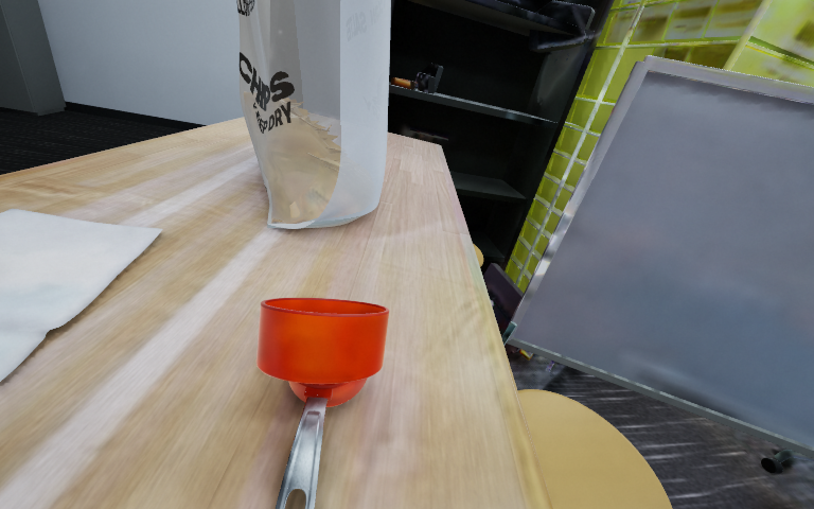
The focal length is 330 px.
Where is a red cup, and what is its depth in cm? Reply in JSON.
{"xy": [312, 332], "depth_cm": 15.8}
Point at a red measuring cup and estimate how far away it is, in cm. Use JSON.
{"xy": [312, 422], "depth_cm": 18.5}
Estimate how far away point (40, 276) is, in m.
0.26
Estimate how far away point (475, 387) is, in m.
0.26
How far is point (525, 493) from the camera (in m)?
0.20
